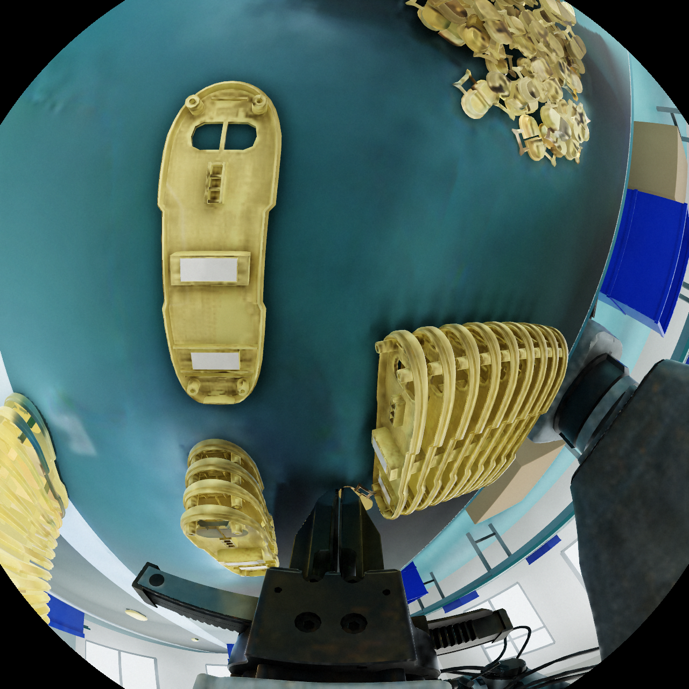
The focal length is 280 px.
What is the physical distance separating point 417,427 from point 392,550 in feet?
0.753

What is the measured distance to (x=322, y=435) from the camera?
0.379ft

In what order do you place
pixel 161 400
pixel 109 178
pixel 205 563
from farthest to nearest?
pixel 205 563, pixel 161 400, pixel 109 178

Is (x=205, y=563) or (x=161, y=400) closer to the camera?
(x=161, y=400)

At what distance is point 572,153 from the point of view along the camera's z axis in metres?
0.077

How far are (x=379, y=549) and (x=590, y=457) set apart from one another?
0.598 feet

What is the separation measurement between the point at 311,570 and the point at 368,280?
98 mm

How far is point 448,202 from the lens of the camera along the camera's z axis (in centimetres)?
8.2

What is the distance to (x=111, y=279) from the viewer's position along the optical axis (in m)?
0.064

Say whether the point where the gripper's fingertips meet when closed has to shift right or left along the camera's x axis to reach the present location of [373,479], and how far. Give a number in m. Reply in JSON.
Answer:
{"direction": "right", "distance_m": 0.018}

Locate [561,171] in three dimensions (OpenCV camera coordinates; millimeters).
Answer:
(100, -80, 85)

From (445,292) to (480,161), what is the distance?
0.051 meters

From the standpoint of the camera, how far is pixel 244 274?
0.226 feet

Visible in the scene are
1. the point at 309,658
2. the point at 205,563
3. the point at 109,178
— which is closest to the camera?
the point at 309,658

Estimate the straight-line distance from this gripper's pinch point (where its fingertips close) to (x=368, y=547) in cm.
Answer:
5.0

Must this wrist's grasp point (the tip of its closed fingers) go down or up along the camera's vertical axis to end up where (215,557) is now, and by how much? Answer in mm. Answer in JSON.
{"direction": "down", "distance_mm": 26}

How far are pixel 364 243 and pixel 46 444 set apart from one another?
167 millimetres

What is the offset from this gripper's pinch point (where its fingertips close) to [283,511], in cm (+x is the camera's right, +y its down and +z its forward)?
(-3.2, 1.9, 0.3)

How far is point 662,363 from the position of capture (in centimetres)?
10.2

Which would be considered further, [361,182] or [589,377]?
[589,377]

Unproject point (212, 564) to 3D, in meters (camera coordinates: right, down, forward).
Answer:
(-0.107, 0.178, 0.161)

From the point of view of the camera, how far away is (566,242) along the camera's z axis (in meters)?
0.104

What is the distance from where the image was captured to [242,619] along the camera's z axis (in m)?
0.045

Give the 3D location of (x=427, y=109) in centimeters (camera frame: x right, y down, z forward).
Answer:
(2.6, -7.5, 6.4)

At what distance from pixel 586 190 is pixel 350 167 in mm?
131

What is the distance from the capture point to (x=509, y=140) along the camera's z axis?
0.074m

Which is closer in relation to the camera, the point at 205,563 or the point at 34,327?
the point at 34,327
